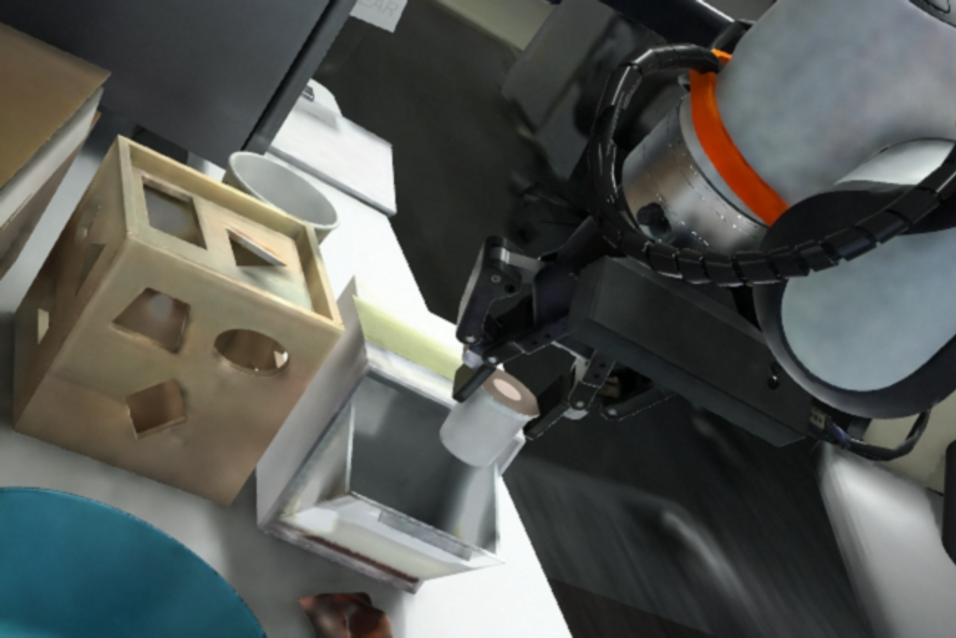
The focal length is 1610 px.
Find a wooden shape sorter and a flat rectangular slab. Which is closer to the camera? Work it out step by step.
Wooden shape sorter: at (182, 368), depth ≈ 93.1 cm
Flat rectangular slab: at (313, 142), depth ≈ 165.3 cm
Compare the depths: 93.1 < 165.3
Closer: wooden shape sorter
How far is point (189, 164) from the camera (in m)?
1.43
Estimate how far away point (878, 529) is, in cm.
241.5
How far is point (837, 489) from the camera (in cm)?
252.1
